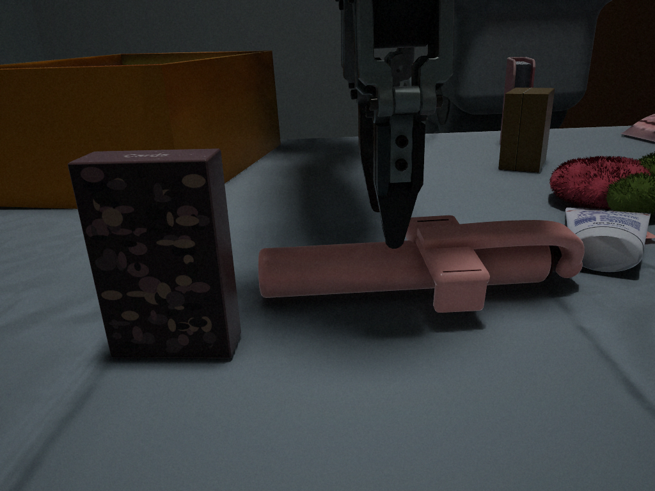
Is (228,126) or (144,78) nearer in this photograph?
(144,78)

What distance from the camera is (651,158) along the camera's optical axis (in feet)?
1.295

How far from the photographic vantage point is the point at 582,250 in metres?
0.269

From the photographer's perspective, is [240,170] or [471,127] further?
[471,127]

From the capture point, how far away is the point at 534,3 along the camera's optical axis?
0.732m

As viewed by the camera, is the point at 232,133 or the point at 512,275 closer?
the point at 512,275

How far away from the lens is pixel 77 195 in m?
0.203

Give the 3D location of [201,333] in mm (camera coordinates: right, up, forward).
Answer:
(-55, -38, 224)

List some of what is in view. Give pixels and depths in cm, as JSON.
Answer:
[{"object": "small brown box", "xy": [517, 149], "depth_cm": 50.9}, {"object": "white lotion tube", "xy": [600, 241], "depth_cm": 28.9}, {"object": "pink cylindrical gadget", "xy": [496, 257], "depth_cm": 27.1}, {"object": "dark brown spotted box", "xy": [181, 230], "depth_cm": 20.6}]

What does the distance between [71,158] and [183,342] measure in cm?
28.0

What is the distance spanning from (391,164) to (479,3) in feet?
2.054

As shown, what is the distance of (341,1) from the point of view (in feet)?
0.829

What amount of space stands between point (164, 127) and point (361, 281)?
22.7 centimetres

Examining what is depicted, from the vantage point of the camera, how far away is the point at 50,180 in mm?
443

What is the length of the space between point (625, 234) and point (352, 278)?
0.156 metres

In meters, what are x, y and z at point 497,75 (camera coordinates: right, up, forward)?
(0.254, 0.255, 0.772)

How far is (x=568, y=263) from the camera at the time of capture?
276mm

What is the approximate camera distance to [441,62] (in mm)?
199
